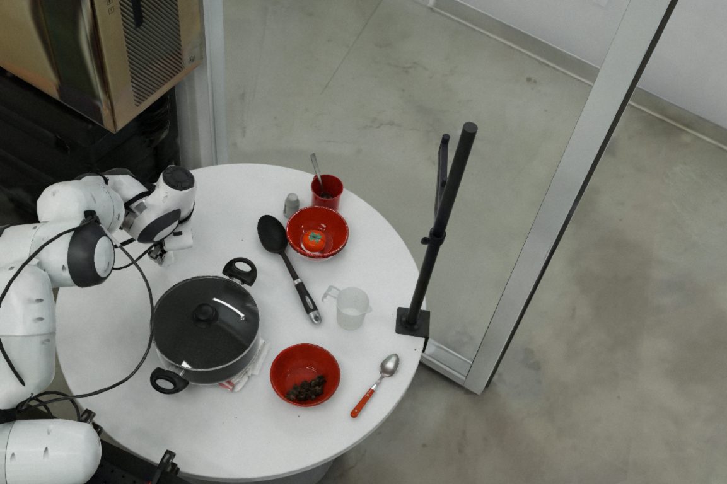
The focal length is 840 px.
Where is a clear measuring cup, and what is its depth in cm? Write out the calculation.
Location: (354, 299)
Opposite edges: (329, 285), (363, 320)
Size in the image = √((363 - 329)² + (320 - 285)²) = 49 px
True size ≈ 12.0 cm
Distance from the camera = focal length × true size / size in the image = 840 × 12.0 / 49 = 205.7 cm
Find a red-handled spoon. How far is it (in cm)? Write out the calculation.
Location: (386, 365)
Opposite edges: (355, 417), (397, 354)
Size in the image = √((397 - 355)² + (417 - 354)²) = 76 px
True size ≈ 18.9 cm
Distance from the camera = focal length × true size / size in the image = 840 × 18.9 / 76 = 208.9 cm
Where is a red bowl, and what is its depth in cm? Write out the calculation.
Location: (308, 368)
Opposite edges: (269, 375), (340, 375)
Size in the image = 340 - 269 = 71 px
True size ≈ 16.2 cm
Distance from the camera = focal length × true size / size in the image = 840 × 16.2 / 71 = 191.7 cm
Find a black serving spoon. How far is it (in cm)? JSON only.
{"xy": [267, 227], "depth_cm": 222.6}
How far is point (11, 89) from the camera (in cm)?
216.9
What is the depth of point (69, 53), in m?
1.960
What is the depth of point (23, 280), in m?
1.301
